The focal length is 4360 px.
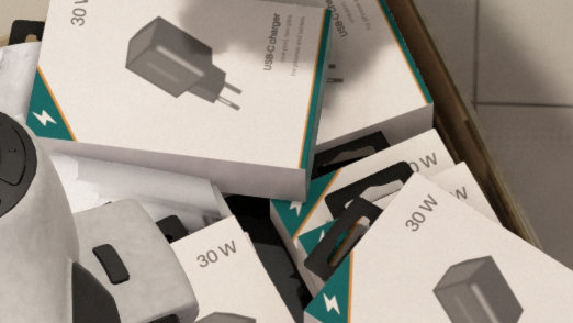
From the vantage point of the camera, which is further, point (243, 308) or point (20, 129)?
point (243, 308)

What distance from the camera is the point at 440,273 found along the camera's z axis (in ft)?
7.211

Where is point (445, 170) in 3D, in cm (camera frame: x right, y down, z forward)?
(8.2, 0.5, 226.7)

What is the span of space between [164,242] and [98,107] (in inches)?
13.41

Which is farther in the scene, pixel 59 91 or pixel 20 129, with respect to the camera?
pixel 59 91

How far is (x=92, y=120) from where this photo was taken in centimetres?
228.3

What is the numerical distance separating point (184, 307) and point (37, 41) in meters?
0.497

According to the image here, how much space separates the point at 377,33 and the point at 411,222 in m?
0.171

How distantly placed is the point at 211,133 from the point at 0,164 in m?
0.485

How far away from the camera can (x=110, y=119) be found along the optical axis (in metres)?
2.283

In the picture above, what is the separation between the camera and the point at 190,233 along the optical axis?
2274 millimetres

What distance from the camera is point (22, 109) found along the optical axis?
7.535 ft

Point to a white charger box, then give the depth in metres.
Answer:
[463, 304], 2.189 metres

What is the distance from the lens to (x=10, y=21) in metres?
2.574

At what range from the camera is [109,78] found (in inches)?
90.33

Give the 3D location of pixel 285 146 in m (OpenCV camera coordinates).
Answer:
(0.000, -0.008, 2.274)

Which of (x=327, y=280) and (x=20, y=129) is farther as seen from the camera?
(x=327, y=280)

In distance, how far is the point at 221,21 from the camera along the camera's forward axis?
2.310 meters
